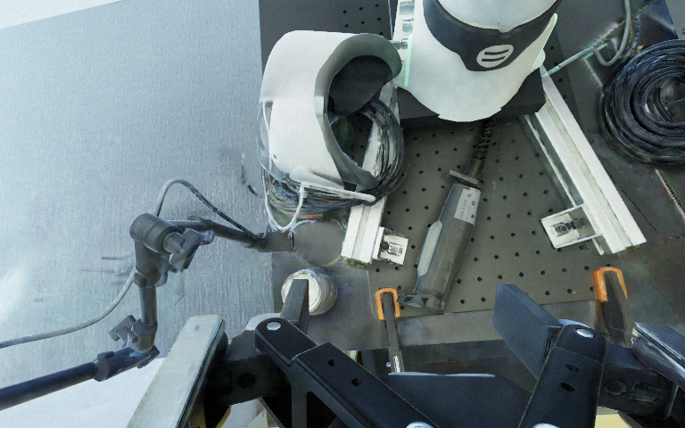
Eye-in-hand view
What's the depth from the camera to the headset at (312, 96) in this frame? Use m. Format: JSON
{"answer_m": 0.348}
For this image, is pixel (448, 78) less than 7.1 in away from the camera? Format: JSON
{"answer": false}
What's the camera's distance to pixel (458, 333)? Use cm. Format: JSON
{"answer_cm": 43.2}
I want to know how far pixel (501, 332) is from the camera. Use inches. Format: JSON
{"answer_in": 5.8}
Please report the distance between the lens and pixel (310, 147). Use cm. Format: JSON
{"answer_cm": 34.4}
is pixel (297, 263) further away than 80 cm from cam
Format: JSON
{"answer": false}
